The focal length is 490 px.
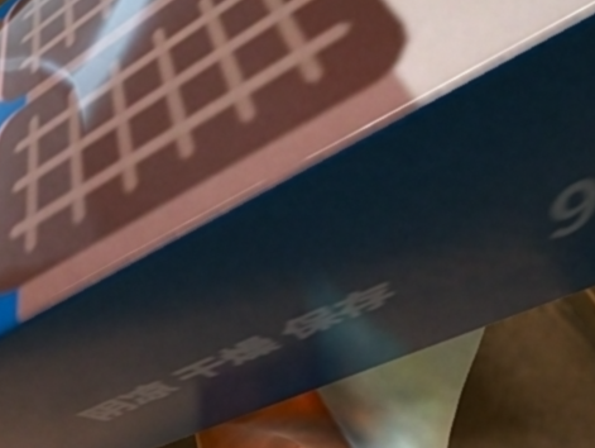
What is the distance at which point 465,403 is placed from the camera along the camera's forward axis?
0.126 m

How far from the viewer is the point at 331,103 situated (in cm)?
3.2

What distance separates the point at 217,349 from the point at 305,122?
2.8 centimetres

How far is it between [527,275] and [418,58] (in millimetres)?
34

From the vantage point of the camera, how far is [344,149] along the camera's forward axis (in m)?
0.031

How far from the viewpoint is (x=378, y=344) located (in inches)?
2.45

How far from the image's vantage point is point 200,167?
0.035 metres

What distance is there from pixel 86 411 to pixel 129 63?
1.54 inches

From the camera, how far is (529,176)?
0.131 feet

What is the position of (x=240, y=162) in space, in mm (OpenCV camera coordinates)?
(-4, -4, 33)

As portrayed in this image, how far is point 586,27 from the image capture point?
1.14 inches

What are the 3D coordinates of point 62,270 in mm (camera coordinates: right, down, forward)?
(-18, 3, 36)

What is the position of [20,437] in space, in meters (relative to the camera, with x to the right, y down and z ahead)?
(-0.033, 0.025, 0.055)

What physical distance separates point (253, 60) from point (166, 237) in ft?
0.050

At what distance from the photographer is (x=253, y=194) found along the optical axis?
0.105ft

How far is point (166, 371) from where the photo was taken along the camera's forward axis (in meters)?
0.051
